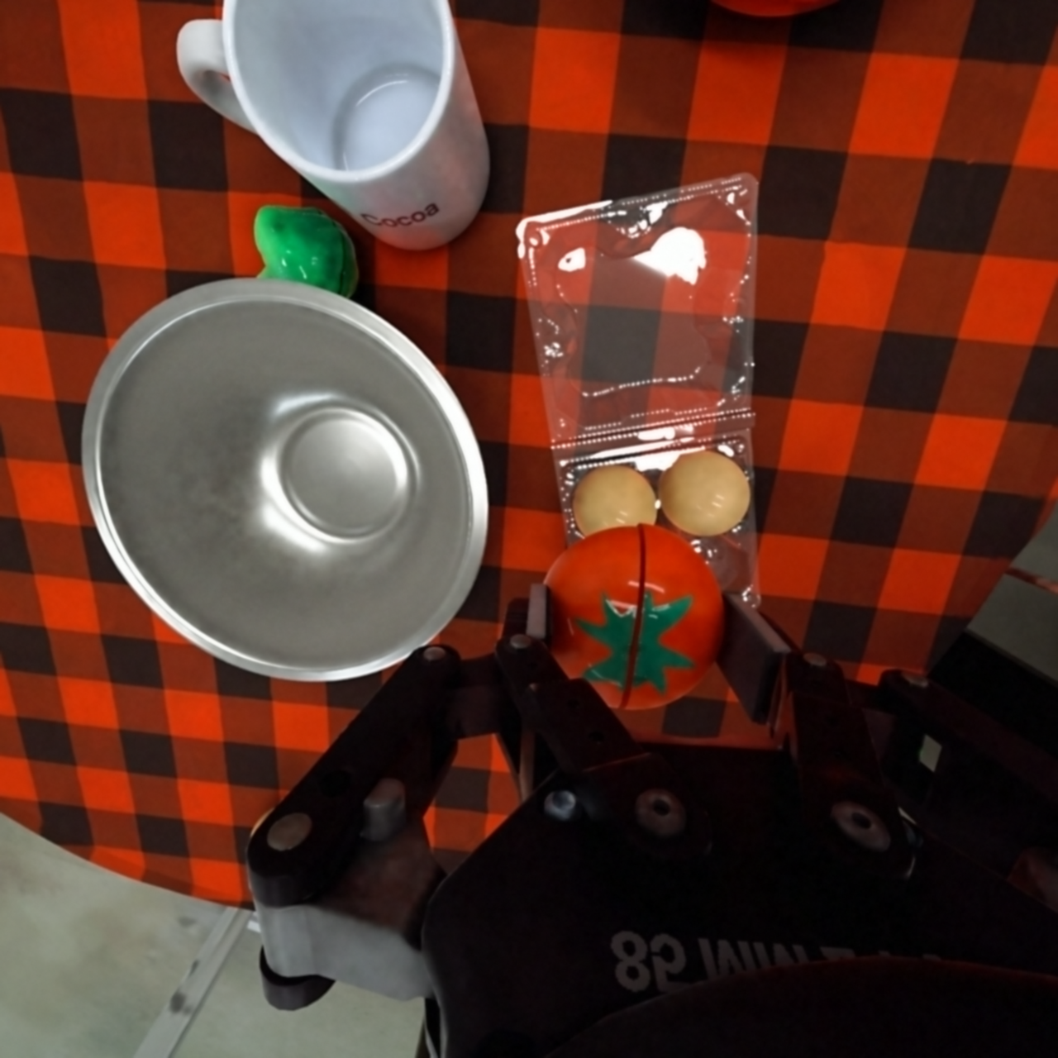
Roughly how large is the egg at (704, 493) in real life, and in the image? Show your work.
True size ≈ 4.5 cm
Opposite edges: (658, 493), (749, 493)
Apparent size = 749 - 658 = 91 px
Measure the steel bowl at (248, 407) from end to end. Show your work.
True size ≈ 19.8 cm
Opposite edges: (131, 325), (438, 633)
Apparent size = sqrt((438 - 131)^2 + (633 - 325)^2) = 435 px
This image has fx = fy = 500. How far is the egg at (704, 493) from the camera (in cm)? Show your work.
Distance from the camera = focal length * true size / apparent size = 500 * 4.5 / 91 = 24.7 cm
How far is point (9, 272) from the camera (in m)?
0.29
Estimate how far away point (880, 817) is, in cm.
6.8
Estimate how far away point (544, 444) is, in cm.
30.5
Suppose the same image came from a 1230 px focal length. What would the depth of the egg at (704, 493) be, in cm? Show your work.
Distance from the camera = focal length * true size / apparent size = 1230 * 4.5 / 91 = 60.8 cm
